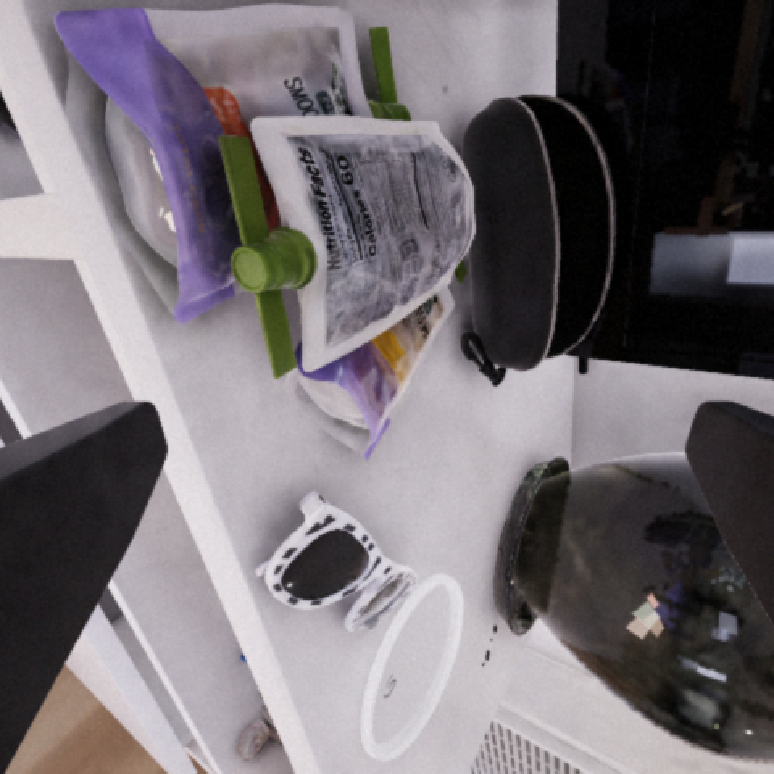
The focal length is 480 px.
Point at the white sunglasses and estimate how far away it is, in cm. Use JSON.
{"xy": [321, 563], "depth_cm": 19.5}
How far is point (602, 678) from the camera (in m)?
0.393
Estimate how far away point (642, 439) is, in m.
0.619
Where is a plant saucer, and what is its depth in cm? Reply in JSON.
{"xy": [520, 607], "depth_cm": 51.5}
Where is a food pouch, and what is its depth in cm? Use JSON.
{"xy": [344, 257], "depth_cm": 15.7}
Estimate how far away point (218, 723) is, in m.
0.454
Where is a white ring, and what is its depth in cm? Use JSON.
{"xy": [400, 711], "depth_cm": 32.4}
